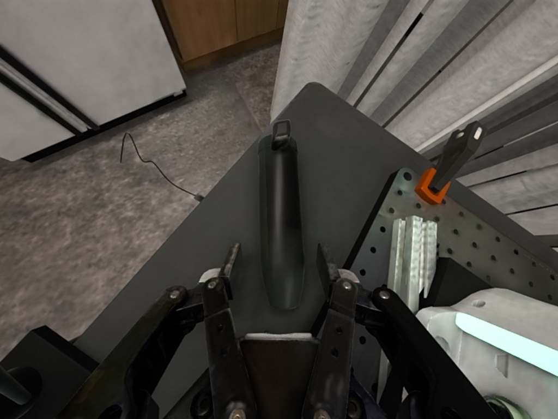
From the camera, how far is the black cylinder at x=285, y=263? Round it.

0.13 m

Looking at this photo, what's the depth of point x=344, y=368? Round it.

0.06 m

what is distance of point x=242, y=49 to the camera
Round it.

1.20 m

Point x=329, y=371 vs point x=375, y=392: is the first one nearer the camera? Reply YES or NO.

YES

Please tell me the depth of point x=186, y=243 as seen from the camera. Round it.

0.16 m

